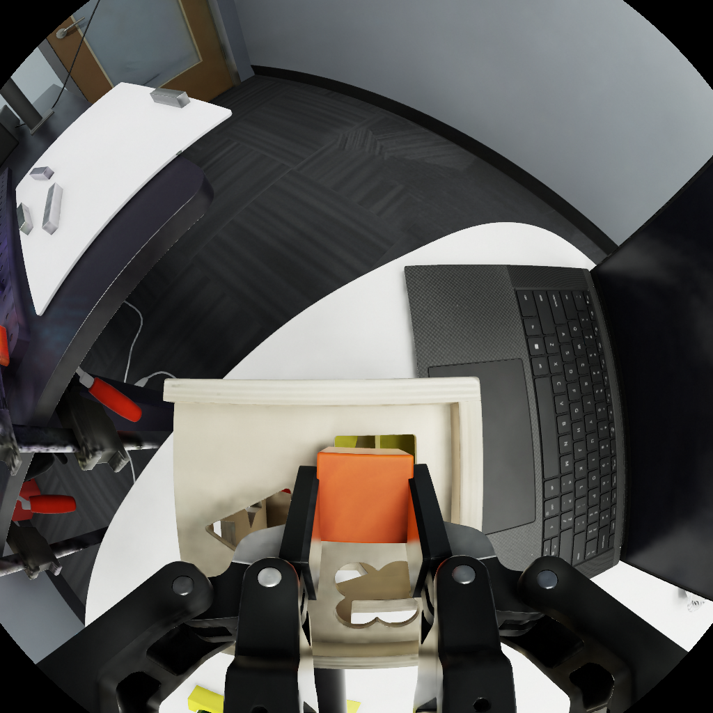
<question>How far do you reckon the white board near (x=99, y=163) is from the metal bar near (x=178, y=102), in centimeters? Roughly is fine. Reply in plain English.</question>
<answer>They're about 8cm apart.</answer>
<question>Distance from pixel (x=388, y=640) to pixel (x=221, y=648), in centimeters? Roughly is fine. Reply in plain English.</question>
<answer>My estimate is 10cm.</answer>
<question>Out of pixel (x=180, y=460) and the metal bar near (x=178, y=102), which one is the farther away? Reply in plain English.</question>
<answer>It's the metal bar near (x=178, y=102).</answer>
<question>How far from the camera would you say the white board near (x=99, y=163) is, in centimeters? Roughly is fine. Reply in plain English.</question>
<answer>The depth is 15cm.</answer>
<question>Find the distance between pixel (x=388, y=640) and the camera. I need it in centimeters. Roughly is fine. Reply in plain English.</question>
<answer>Roughly 10cm.</answer>
<question>Work out how far pixel (x=221, y=648) is from the camera's viewpoint. I need it in centimeters. Roughly is fine. Reply in plain English.</question>
<answer>Looks like 5cm.</answer>
